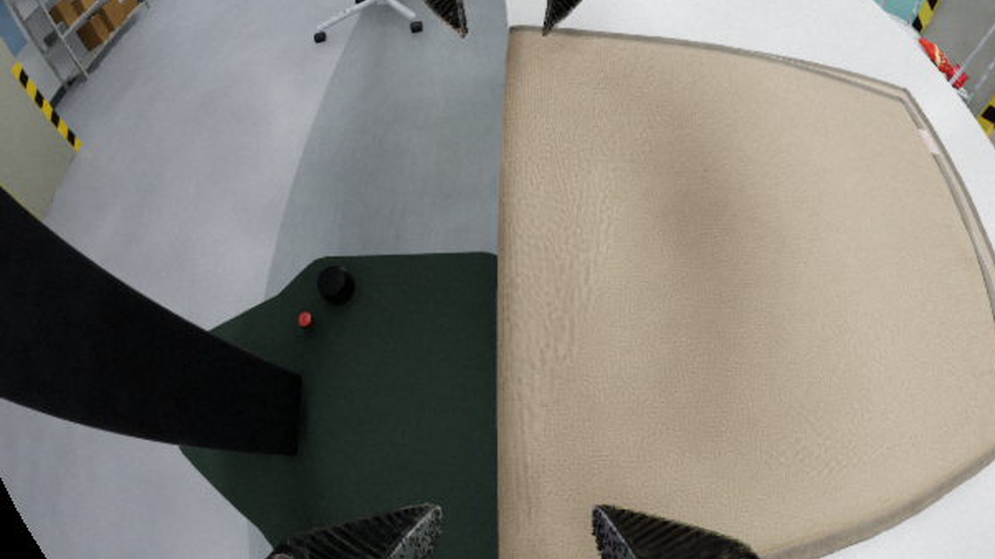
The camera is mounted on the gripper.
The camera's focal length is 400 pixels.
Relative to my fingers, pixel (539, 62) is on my right.
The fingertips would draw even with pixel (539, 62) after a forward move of 10.7 centimetres.
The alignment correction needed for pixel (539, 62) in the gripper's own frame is 1.1 centimetres to the right and 21.7 centimetres up.
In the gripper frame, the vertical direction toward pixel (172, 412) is down.
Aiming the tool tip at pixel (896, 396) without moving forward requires 19.6 centimetres to the right and 1.0 centimetres up.
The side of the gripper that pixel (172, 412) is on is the left.
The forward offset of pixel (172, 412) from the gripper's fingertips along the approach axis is 18.1 centimetres.
